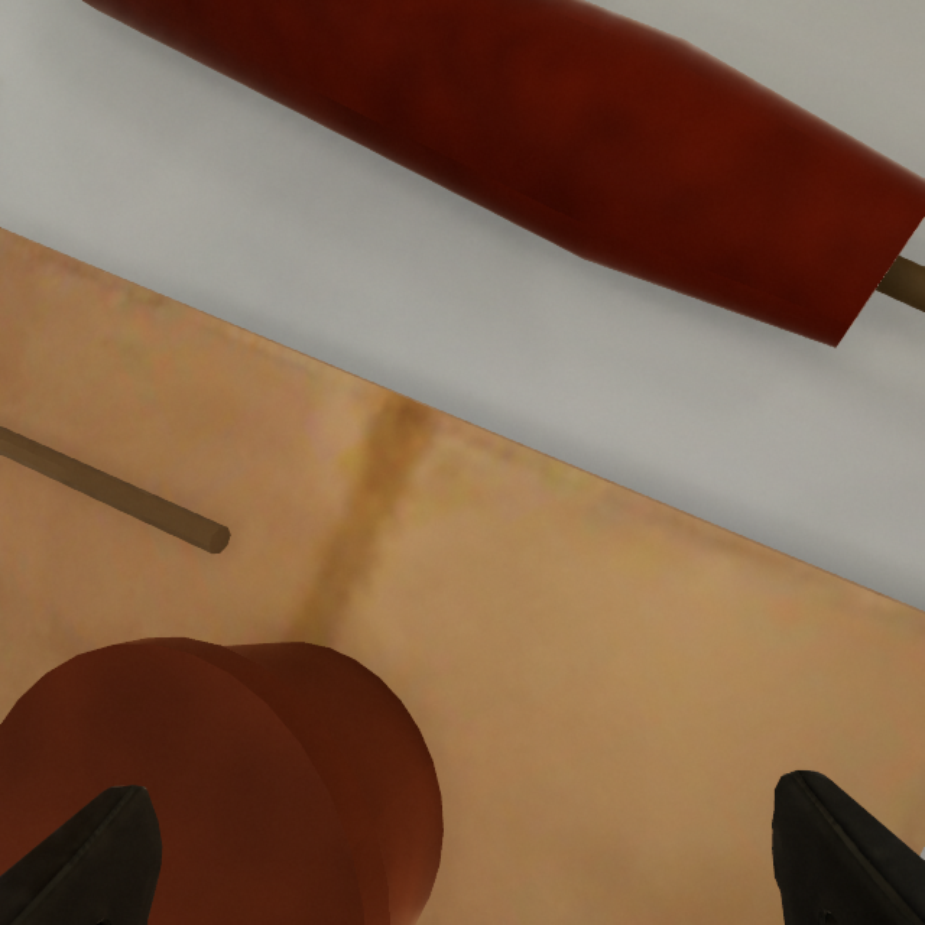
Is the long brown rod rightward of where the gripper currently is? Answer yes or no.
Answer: no
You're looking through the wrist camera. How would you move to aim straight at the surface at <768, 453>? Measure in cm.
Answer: right 7.7 cm / up 0.5 cm
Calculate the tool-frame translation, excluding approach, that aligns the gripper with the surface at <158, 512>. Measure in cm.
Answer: left 9.5 cm / down 3.0 cm
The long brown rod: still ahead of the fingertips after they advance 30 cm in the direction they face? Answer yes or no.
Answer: no
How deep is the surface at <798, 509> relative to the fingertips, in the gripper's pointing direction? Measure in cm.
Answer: 8.8 cm
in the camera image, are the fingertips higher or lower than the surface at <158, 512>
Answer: lower
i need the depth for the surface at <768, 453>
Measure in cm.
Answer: 18.0 cm
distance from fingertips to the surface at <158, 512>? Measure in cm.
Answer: 16.2 cm
